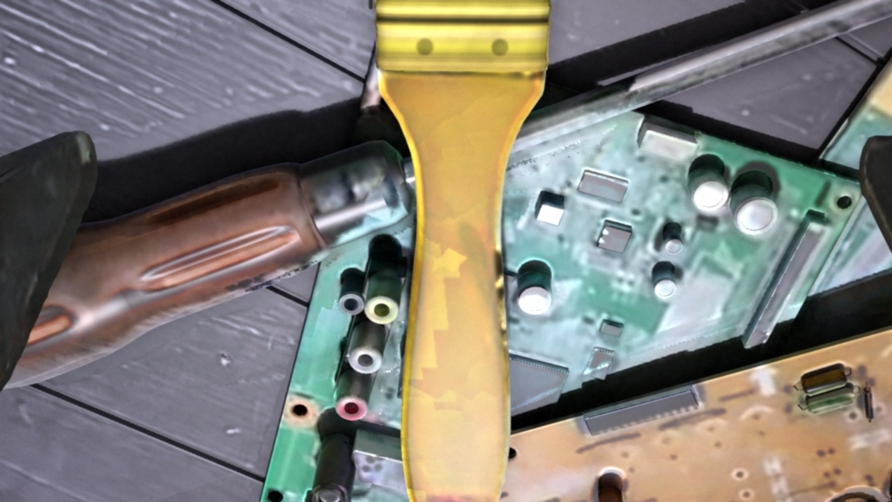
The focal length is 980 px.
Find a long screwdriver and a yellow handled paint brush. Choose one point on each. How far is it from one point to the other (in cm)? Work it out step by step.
Long screwdriver: at (86, 309), depth: about 21.5 cm
Yellow handled paint brush: at (458, 372), depth: about 22.5 cm
Offset across the image: about 8.3 cm
Depth offset = 22.5 - 21.5 = 1.0 cm
Total distance = sqrt(offset across the image^2 + depth offset^2) = sqrt(8.3^2 + 1.0^2) = 8.4 cm
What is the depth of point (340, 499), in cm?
25.0
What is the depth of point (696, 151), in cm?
22.5
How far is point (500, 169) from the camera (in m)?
0.207
